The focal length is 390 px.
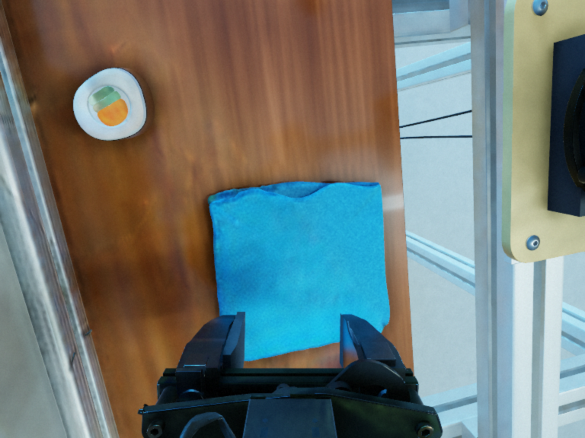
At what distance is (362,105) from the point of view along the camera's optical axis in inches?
9.17

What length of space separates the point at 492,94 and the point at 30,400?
290 millimetres

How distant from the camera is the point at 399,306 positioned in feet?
0.873

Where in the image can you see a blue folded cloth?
(273,261)

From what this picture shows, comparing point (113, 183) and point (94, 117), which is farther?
point (113, 183)

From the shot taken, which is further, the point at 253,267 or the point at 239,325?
the point at 253,267

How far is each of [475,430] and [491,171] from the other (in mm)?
212

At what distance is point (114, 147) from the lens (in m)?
0.209

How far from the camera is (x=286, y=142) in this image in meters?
0.228

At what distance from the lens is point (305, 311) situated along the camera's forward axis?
0.244m

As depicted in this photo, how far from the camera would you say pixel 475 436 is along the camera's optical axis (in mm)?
306

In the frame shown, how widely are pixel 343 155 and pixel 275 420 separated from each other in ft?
0.525

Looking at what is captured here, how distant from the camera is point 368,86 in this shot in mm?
231

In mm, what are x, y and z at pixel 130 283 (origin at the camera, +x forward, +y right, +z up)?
(225, -94, -38)

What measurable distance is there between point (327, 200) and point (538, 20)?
0.454 feet

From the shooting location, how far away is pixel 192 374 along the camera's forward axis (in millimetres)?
142

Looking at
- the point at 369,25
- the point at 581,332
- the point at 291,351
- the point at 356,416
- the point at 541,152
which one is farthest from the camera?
the point at 581,332

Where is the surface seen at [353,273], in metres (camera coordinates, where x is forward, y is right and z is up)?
(0.246, 0.039, -0.035)
